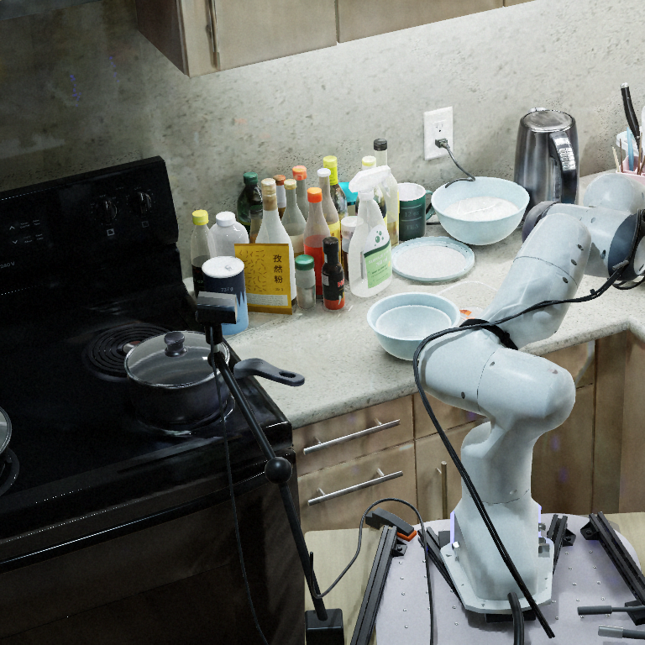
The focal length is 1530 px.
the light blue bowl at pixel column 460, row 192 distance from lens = 352 cm
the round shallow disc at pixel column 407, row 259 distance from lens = 339 cm
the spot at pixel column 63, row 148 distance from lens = 312 cm
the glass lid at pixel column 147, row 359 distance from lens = 280 cm
